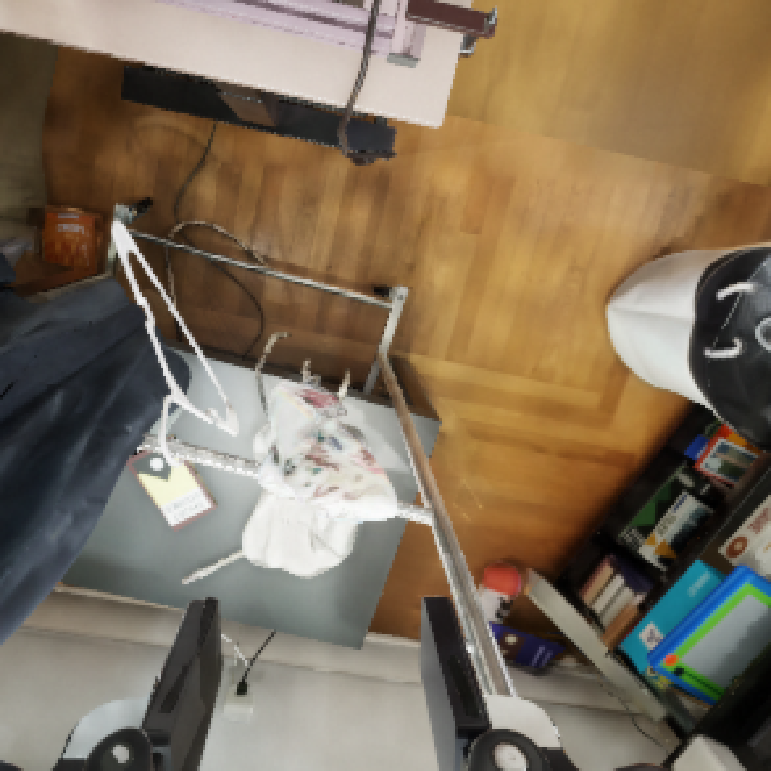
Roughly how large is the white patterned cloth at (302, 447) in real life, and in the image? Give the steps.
Physical span ≈ 19.7 cm
Edge pixels: (271, 396), (348, 520)
Span in the image = √((348 − 271)² + (520 − 396)²) = 146 px
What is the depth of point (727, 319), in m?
1.110
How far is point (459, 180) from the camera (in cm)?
143.0
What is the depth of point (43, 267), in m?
1.448
